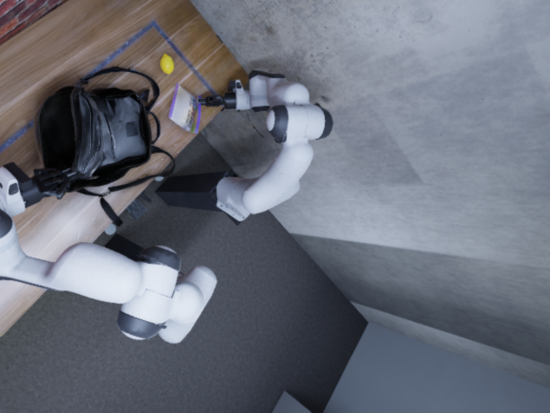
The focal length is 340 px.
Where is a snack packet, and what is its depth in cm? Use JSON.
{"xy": [185, 118], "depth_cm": 148.2}
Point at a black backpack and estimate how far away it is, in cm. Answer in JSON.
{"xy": [63, 125], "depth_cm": 114.4}
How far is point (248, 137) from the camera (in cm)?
216.0
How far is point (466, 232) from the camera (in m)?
1.570
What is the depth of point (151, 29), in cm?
149.9
